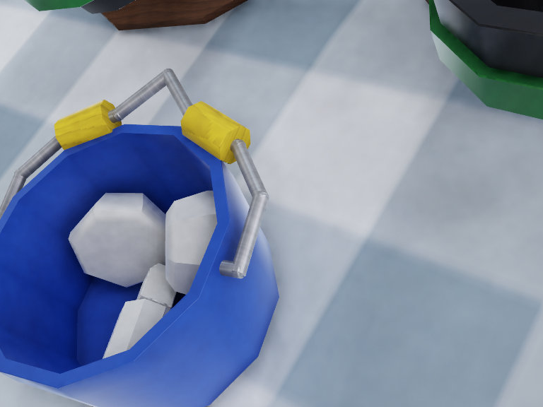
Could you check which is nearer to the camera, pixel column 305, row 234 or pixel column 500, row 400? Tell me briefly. pixel column 500, row 400
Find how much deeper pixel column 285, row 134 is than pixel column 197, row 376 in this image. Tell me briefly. by 6.0 centimetres
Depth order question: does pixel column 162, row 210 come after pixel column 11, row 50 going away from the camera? no
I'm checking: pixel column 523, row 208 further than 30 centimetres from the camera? no
